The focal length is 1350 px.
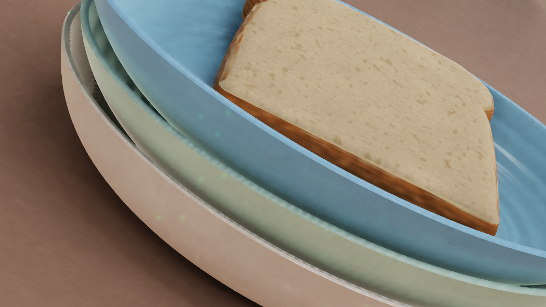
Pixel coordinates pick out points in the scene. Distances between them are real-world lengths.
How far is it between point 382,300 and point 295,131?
63 mm

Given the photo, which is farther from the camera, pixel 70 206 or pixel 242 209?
pixel 70 206

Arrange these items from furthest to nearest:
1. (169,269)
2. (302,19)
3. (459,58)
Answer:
(459,58) → (302,19) → (169,269)

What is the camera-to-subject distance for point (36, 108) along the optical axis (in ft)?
1.454

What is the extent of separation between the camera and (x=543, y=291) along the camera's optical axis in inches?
15.02

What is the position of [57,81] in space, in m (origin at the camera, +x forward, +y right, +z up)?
(0.468, -0.074, 0.025)

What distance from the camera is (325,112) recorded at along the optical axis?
416 mm

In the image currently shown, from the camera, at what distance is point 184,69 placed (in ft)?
1.187

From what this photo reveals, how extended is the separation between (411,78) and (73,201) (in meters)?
0.139

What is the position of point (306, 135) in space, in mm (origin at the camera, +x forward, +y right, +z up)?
(404, 10, 5)

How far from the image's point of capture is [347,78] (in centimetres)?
44.9

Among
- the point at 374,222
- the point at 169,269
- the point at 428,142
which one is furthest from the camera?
the point at 428,142

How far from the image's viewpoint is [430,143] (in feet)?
1.425

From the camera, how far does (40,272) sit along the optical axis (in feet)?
1.183

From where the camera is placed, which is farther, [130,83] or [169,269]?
[130,83]

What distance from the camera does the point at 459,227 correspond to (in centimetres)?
35.6

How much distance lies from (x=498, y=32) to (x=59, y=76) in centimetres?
40.1

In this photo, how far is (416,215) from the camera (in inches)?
13.88

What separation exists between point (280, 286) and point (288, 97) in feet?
0.222

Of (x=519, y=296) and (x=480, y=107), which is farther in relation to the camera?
(x=480, y=107)

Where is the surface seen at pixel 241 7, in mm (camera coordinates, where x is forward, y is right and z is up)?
(512, -12, 55)

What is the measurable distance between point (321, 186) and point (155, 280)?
6.1cm
